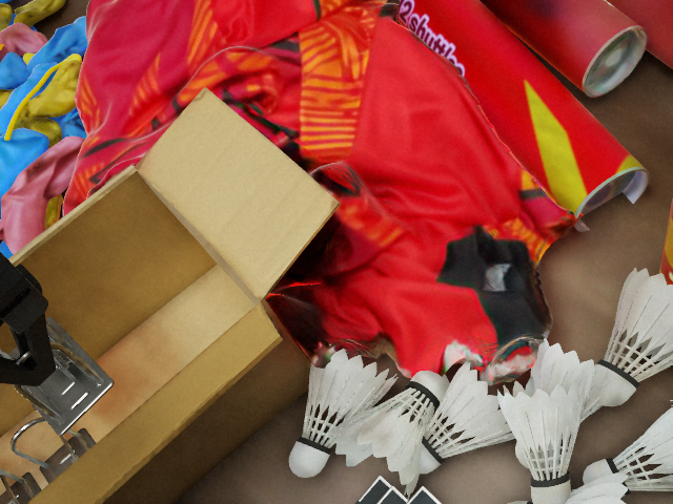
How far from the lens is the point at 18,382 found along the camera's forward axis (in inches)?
17.88

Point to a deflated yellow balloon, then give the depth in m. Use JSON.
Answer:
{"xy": [52, 96], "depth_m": 0.774}

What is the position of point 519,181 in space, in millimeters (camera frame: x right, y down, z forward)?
(128, -50, 594)

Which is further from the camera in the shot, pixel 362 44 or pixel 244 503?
pixel 362 44

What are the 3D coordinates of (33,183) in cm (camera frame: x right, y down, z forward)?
(-26.0, -5.9, 72.7)

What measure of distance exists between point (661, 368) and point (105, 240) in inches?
14.77

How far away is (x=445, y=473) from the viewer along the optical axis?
1.833 feet

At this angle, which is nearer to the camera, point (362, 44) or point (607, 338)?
point (607, 338)

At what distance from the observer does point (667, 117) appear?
645mm

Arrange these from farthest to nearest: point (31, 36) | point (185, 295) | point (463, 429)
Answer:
point (31, 36)
point (185, 295)
point (463, 429)

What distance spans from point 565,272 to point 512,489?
0.16 meters

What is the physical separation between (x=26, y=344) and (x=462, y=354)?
0.27 meters

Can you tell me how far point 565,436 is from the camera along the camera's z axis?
1.640ft

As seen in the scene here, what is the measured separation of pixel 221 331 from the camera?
0.65 metres

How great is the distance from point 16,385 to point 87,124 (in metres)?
0.33

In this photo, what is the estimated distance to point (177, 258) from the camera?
642mm

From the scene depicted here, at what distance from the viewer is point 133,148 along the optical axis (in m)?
0.64

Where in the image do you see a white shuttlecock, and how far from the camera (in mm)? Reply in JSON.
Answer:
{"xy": [402, 436], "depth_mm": 538}

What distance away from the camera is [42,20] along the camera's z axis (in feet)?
2.88
